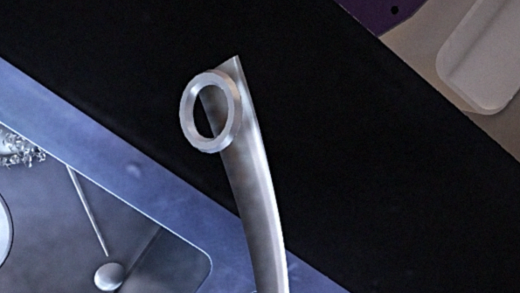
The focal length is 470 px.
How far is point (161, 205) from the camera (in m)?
0.227
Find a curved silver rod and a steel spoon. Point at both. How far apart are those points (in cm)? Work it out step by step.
Curved silver rod: pixel (238, 147), depth ≈ 10.4 cm
Steel spoon: pixel (109, 272), depth ≈ 42.4 cm
Offset across the image ≈ 12.4 cm
Depth offset = 42.4 − 10.4 = 32.0 cm
Distance = √(offset across the image² + depth offset²) = √(12.4² + 32.0²) = 34.3 cm
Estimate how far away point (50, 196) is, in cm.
40.7
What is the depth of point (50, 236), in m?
0.416
